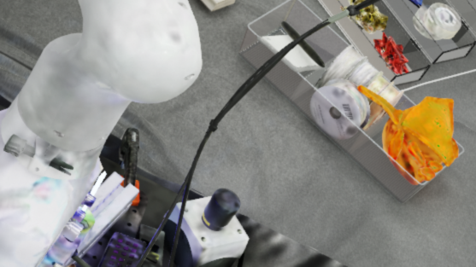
Prompt: check: width of the clear tape roll @ 439,25 < 0.037 metres? Yes or no?
Response: no

Prompt: What's the distance from my viewpoint to the clear tape roll @ 439,25? No need to be exact. Tell me briefly.
Response: About 2.8 metres.

Prompt: Estimate how far from the lens the crumpled orange material is. No need to be exact. Tell me briefly.
Response: 2.6 metres or so.

